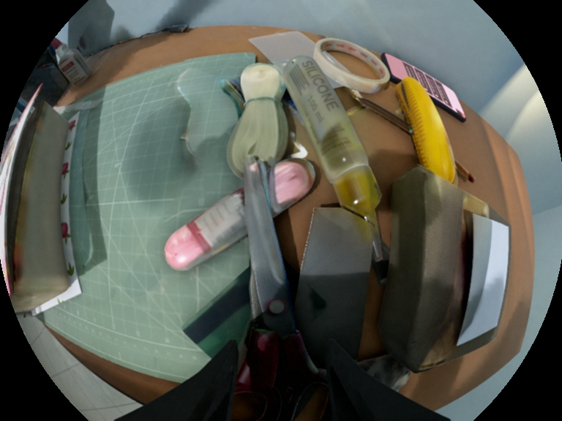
The direct distance between the floral covered booklet seen at 61,175 and the translucent silicone bottle seen at 322,122 works out to 10.3 inches.
The long scissors seen at 268,267 appears at a camera distance of 4.1 inches.
The cream masking tape roll seen at 334,71 lies at roughly 6.0 inches from the camera.
The thin dark stick seen at 402,123 and the long scissors seen at 268,267 are 6.6 inches apart.
The distance from the camera to the white paper slip seen at 490,246 is 3.2 inches.
Of the translucent silicone bottle seen at 322,122 and the thin dark stick seen at 402,123, the one in front from the camera's view is the translucent silicone bottle.
The z-distance from the camera to the floral covered booklet seen at 61,175 is 4.4 inches.
Depth comparison of the surface at 480,135 and the surface at 83,157: the farther is the surface at 480,135.
